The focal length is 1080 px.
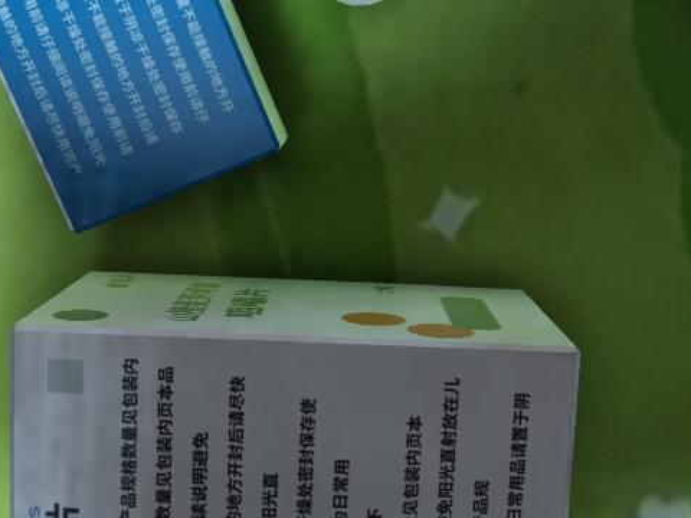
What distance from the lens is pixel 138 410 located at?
0.416 feet

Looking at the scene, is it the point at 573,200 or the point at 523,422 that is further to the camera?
the point at 573,200

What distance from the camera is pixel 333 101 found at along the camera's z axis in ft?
0.53

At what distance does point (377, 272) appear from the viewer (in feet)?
0.54

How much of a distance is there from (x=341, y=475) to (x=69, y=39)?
0.207 feet

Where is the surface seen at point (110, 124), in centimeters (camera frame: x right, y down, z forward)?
(-3.0, -1.7, 13.7)

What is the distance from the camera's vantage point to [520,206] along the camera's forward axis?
0.16 metres

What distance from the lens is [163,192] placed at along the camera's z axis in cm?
13.8

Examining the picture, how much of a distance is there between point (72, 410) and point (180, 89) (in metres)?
0.04

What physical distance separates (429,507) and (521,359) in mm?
21

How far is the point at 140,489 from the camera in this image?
12.8 cm

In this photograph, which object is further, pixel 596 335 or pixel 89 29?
pixel 596 335

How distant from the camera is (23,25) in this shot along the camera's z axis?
0.441 feet

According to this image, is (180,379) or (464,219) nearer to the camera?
(180,379)

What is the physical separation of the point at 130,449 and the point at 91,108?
4.3 centimetres

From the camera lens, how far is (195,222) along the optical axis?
0.16 metres

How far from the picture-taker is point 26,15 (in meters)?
0.13

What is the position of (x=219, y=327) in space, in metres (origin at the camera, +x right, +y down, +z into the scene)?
(-0.015, 0.008, 0.129)

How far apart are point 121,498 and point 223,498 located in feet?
0.04

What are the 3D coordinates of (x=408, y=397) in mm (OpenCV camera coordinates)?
(7, 16, 127)

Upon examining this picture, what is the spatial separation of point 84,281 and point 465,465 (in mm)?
62
